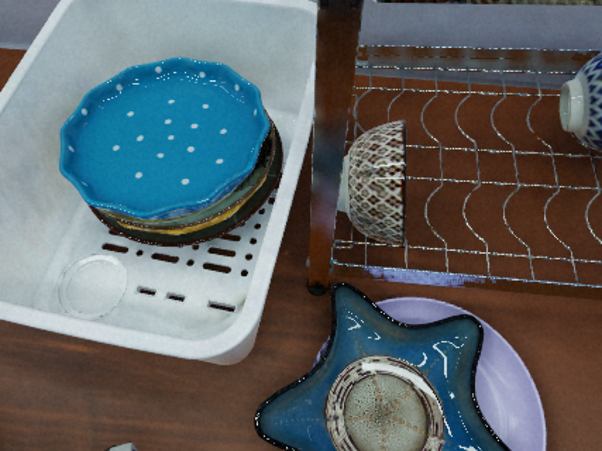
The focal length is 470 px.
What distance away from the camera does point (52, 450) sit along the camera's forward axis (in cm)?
42.2

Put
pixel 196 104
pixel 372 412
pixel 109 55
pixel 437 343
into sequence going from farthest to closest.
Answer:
pixel 109 55, pixel 196 104, pixel 437 343, pixel 372 412

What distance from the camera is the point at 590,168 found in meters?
0.545

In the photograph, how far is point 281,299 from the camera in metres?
0.484

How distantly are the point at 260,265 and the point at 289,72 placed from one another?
0.273 metres

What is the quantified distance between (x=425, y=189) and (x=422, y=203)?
0.019m

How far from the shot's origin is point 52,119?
45.5 centimetres

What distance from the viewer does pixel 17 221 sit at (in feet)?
1.401

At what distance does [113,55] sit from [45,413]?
1.271ft

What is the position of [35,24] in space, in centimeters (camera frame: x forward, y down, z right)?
(64.4, -28.5, -37.5)

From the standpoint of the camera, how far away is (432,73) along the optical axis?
621mm

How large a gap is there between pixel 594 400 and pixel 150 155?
463 mm

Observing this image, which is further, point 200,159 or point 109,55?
point 109,55

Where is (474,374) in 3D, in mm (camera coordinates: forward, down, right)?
(406, 127, 148)

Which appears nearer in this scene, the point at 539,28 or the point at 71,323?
the point at 71,323

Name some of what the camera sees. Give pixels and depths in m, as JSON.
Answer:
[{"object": "metal dish rack", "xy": [330, 140], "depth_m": 0.272}, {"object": "brown patterned bowl", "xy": [382, 190], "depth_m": 0.388}, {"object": "blue polka dot plate", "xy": [148, 150], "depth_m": 0.436}]

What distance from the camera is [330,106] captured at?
248mm

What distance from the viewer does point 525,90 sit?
60.2 cm
